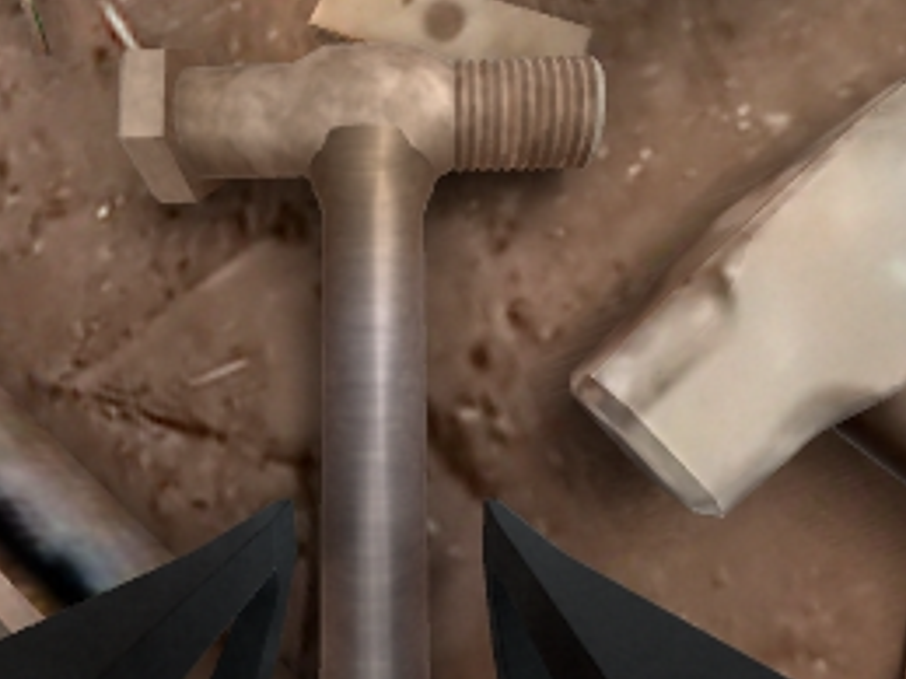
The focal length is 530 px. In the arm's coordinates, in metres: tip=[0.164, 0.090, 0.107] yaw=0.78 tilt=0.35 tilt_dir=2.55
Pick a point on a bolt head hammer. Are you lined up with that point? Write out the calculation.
Bolt head hammer: at (299, 124)
Spot straight below the gripper: (397, 502)
Offset right in the picture ~ -0.020 m
Offset up in the picture ~ 0.087 m
Picture right, in the arm's axes = (cos(yaw), sin(yaw)) = (cos(0.78), sin(0.78)) = (0.711, 0.703)
Picture up, in the arm's axes = (-sin(yaw), cos(yaw)) = (-0.703, 0.711)
Move = offset right * picture right + offset up * picture up = -0.020 * (0.711, 0.703) + 0.087 * (-0.703, 0.711) = (-0.075, 0.048) m
New position = tip + move = (0.164, 0.090) + (-0.075, 0.048) = (0.089, 0.138) m
Distance to move = sqrt((-0.075)**2 + 0.048**2) = 0.089 m
Lined up (within 0.02 m)? 0.089 >= 0.02, so no
